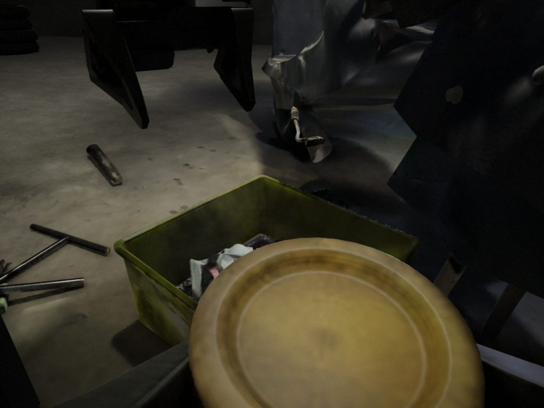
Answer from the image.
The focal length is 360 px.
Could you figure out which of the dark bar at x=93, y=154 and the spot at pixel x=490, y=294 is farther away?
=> I'd go with the dark bar at x=93, y=154.
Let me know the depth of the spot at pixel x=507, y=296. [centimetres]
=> Roughly 53.7 cm from the viewpoint.
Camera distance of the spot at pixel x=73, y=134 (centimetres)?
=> Approximately 140.9 cm.
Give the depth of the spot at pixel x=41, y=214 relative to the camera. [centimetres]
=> The depth is 89.8 cm.
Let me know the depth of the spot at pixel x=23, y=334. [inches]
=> The spot at pixel x=23, y=334 sits about 23.1 in away.
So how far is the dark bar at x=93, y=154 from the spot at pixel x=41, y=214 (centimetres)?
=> 33.2 cm or so.
